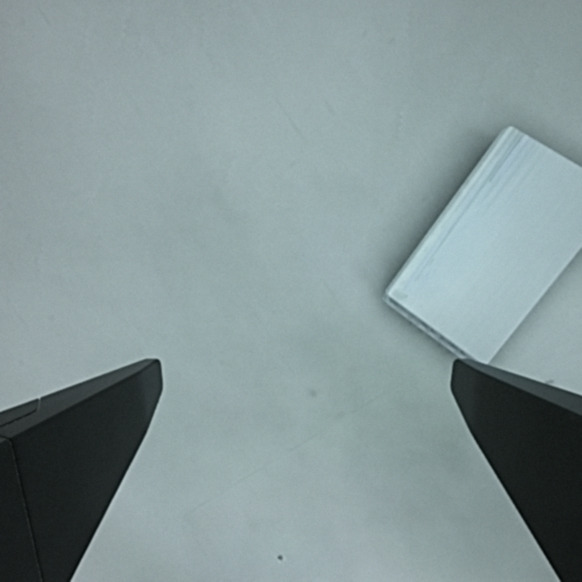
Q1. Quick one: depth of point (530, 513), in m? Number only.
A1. 0.08

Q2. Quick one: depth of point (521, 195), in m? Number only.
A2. 0.16

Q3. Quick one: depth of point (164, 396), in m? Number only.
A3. 0.22

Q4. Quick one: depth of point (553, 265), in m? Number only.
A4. 0.17

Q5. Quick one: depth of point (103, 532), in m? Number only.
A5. 0.25

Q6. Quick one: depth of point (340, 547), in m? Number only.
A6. 0.23

